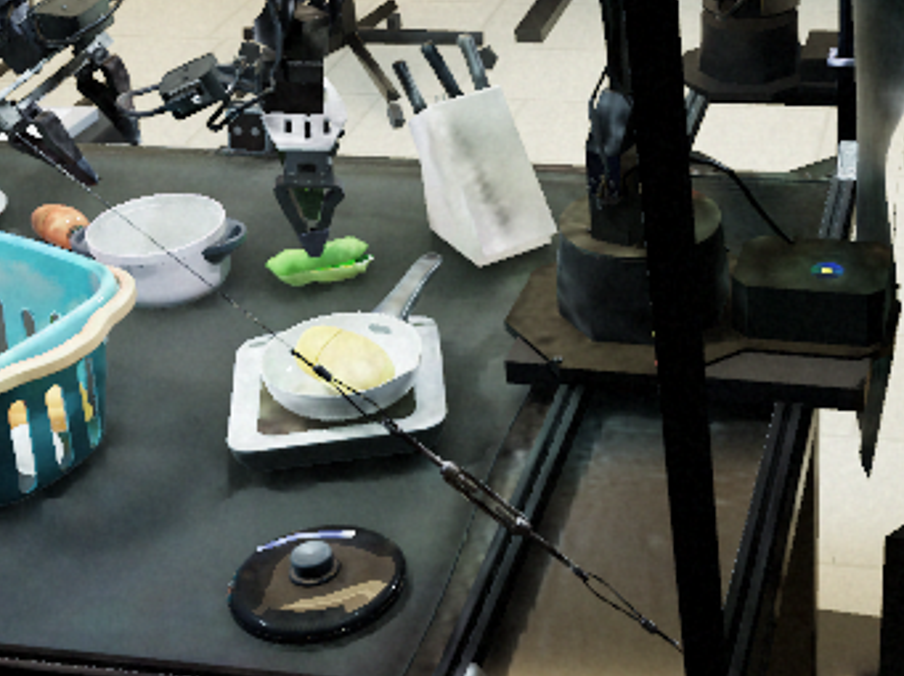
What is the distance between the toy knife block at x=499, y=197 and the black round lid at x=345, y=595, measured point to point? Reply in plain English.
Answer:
That's roughly 0.48 meters.
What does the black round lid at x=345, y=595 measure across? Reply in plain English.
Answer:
Best guess: 0.11 meters.
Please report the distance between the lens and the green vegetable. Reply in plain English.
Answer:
Its depth is about 1.36 meters.
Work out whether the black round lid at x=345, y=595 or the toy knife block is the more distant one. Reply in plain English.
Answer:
The toy knife block is deeper.
